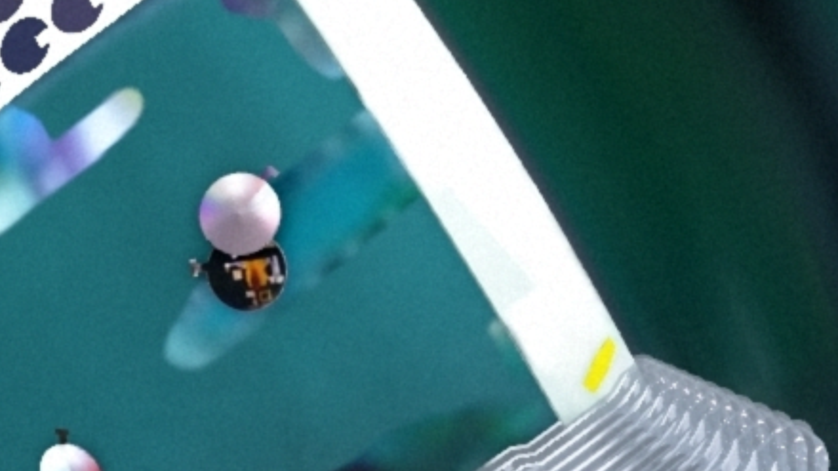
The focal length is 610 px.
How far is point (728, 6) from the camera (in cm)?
33.8
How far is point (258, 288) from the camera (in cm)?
33.6
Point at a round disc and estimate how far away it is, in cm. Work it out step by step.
Position in the image: (231, 216)
Opposite edges: (239, 173), (239, 255)
Apparent size = 255 − 173 = 82 px
Real size ≈ 4.5 cm
Distance from the camera = focal length × real size ÷ apparent size = 610 × 4.5 ÷ 82 = 33.5 cm
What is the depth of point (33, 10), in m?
0.331
